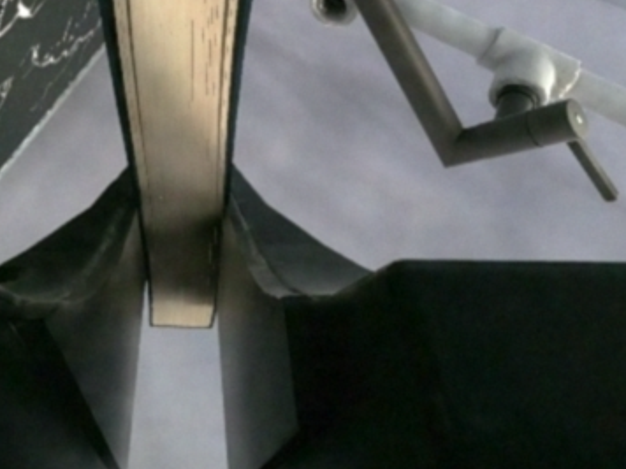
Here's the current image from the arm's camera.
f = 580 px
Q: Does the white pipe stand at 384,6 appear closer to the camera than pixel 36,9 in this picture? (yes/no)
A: No.
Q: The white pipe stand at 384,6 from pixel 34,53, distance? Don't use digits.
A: Twenty-four centimetres.
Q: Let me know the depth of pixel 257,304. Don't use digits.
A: Seven centimetres.
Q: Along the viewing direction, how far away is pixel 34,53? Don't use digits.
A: Thirty-four centimetres.
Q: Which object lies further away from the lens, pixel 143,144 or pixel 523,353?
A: Pixel 143,144.
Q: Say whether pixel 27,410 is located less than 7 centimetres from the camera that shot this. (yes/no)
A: Yes.
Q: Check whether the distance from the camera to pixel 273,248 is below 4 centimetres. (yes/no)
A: No.
